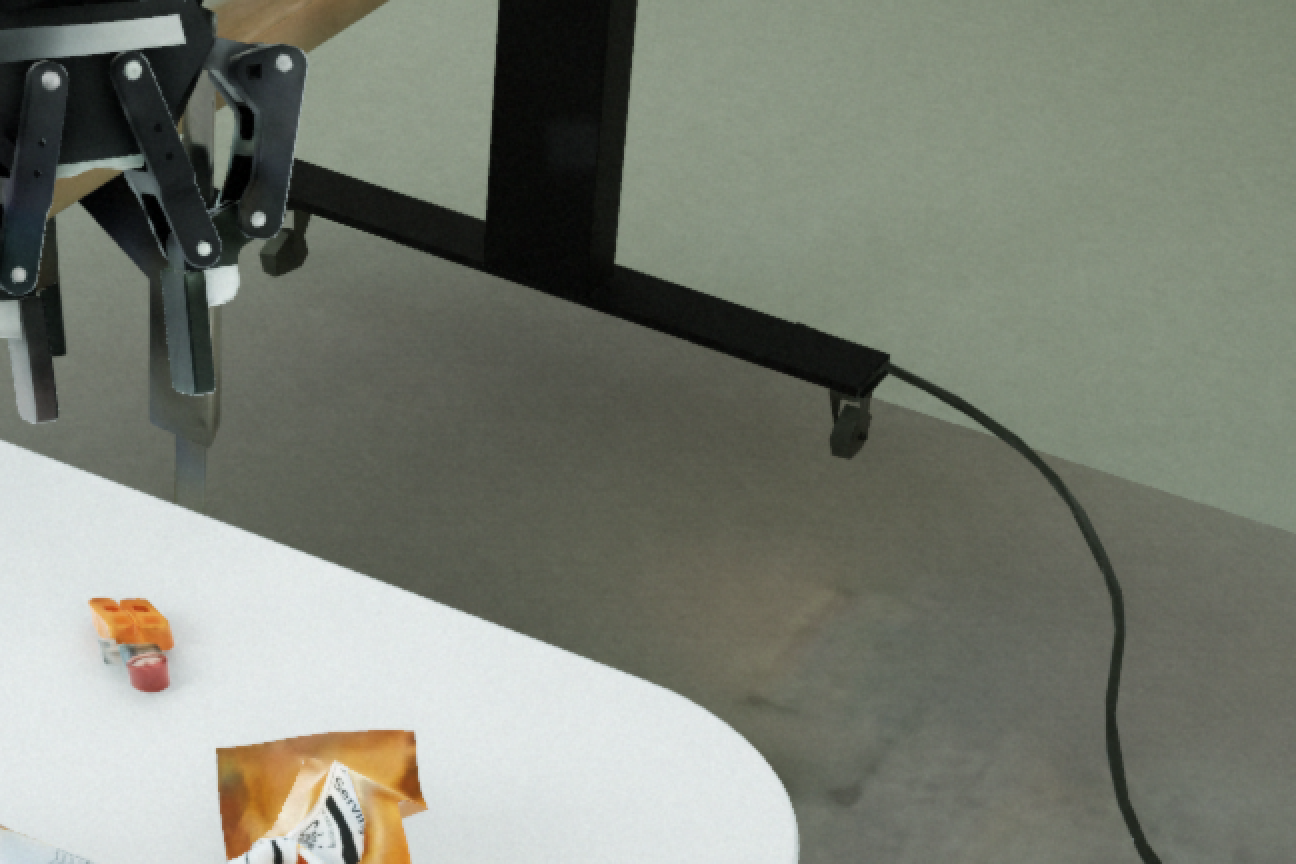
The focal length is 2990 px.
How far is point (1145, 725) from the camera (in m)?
2.20
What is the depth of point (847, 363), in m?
2.46
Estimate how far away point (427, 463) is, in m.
2.44
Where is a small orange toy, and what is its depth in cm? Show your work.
Pixel: (131, 629)
Edges: (98, 645), (174, 645)
Size in pixels = 174 − 98 = 76 px
Physical size ≈ 2.4 cm
Distance = focal length × physical size ÷ size in pixels = 2990 × 2.4 ÷ 76 = 94.4 cm
